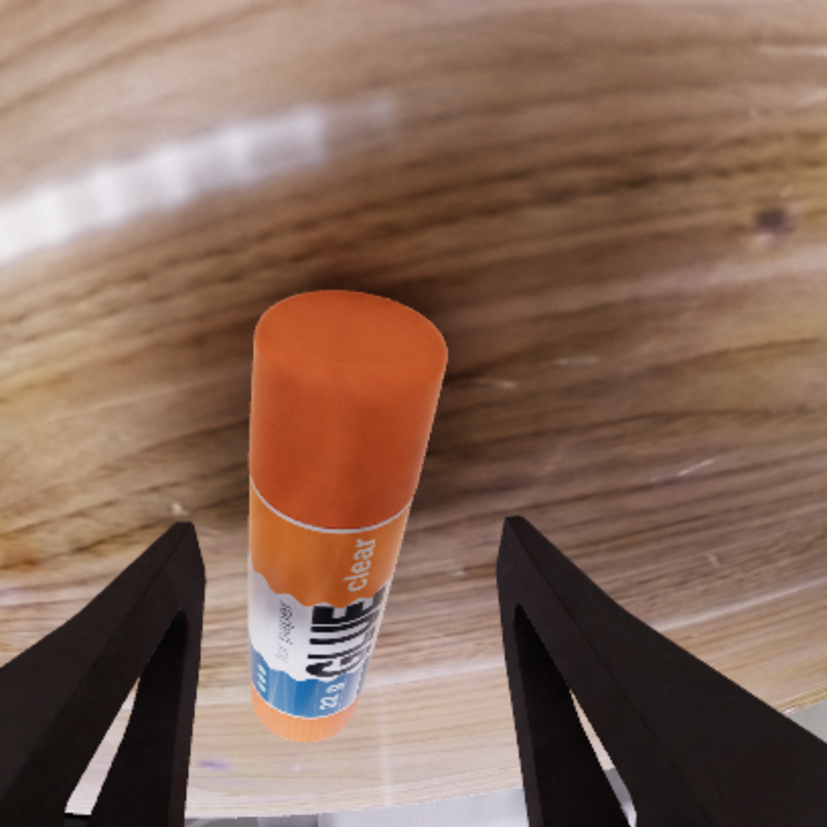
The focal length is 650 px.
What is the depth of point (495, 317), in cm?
10.4
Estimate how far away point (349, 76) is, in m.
0.080
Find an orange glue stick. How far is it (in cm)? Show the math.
Pixel: (331, 645)
Opposite edges: (249, 604), (378, 625)
Apparent size = sqrt((378 - 249)^2 + (625 - 604)^2) = 131 px
Physical size ≈ 2.4 cm
Depth = focal length * physical size / apparent size = 650 * 2.4 / 131 = 11.9 cm
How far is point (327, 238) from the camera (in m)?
0.095
